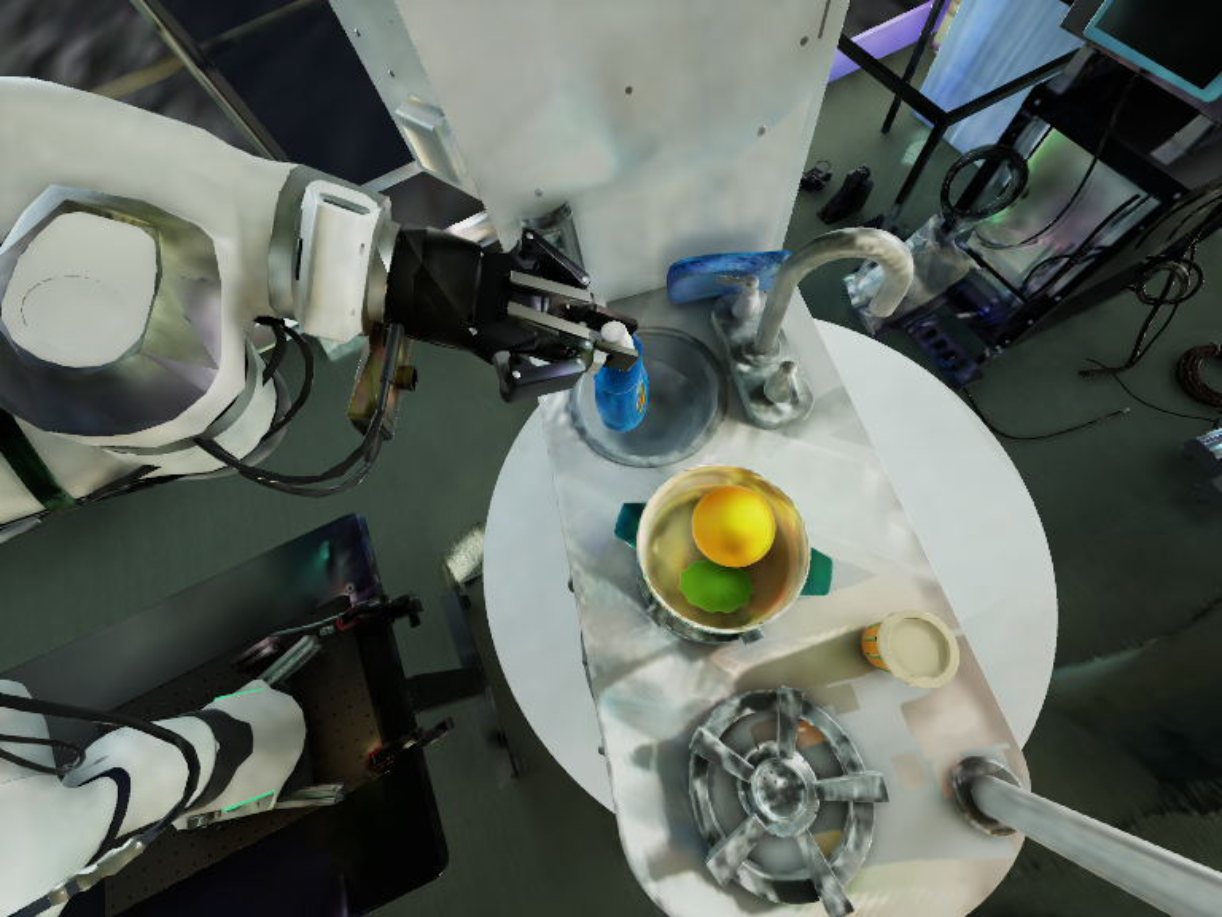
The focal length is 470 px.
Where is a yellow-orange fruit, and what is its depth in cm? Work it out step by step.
Position in the image: (748, 527)
Edges: (692, 526), (774, 526)
Size in pixels = 774 − 692 = 82 px
Real size ≈ 6.0 cm
Distance = focal length × real size ÷ size in pixels = 470 × 6.0 ÷ 82 = 34.4 cm
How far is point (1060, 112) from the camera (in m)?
1.12
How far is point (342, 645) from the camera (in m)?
0.79
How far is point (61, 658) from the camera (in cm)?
85.4
